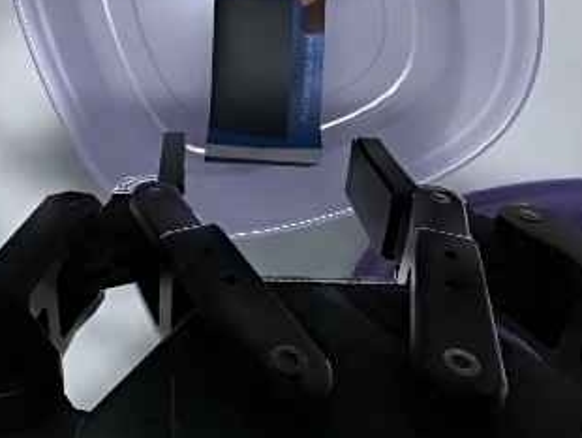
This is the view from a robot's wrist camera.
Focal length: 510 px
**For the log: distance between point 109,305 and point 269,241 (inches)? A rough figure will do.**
3

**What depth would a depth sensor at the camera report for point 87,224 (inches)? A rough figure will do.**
4

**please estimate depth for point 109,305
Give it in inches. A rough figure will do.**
10

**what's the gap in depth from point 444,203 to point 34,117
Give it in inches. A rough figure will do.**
3

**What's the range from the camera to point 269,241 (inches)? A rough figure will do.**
10

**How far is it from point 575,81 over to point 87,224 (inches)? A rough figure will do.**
9

